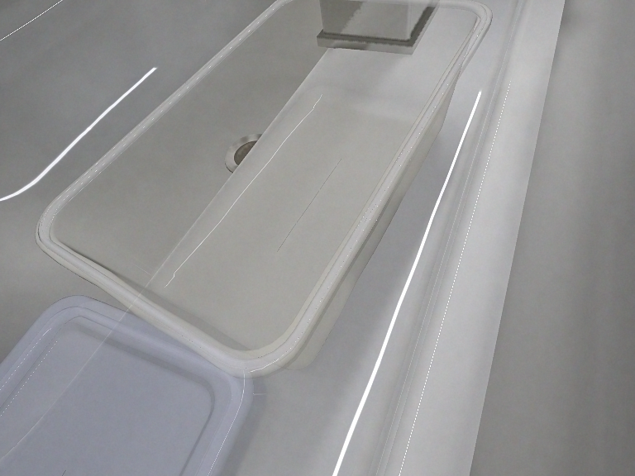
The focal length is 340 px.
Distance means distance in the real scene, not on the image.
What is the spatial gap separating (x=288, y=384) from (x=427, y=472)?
0.138ft

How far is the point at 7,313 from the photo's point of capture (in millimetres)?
245

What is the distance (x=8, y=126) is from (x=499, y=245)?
0.425 metres

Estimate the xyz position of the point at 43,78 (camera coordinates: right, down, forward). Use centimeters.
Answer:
(-27.3, -15.8, 34.1)

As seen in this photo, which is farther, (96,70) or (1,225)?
(96,70)

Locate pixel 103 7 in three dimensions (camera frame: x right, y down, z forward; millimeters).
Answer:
(-234, -252, 375)

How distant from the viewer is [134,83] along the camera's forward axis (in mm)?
400

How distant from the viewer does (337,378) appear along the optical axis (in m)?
0.099

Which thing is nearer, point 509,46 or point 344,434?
point 344,434

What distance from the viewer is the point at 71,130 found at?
0.358 m

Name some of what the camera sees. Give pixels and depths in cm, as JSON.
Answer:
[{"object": "small clear container", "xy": [245, 116], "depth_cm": 13.7}]

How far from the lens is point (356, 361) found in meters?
0.101

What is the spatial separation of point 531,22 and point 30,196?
0.420 m

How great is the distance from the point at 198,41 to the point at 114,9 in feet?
0.320

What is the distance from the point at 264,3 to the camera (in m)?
0.465

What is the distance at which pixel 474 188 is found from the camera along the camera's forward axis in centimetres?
11.4

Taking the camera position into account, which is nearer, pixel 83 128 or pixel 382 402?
pixel 382 402

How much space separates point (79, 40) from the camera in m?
0.362
